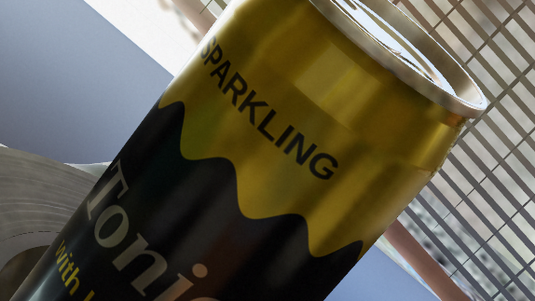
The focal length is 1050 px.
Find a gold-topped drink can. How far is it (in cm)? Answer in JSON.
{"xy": [327, 69], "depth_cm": 19.8}
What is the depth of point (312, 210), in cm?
20.8
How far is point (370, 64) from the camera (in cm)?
19.7
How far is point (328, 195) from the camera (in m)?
0.206
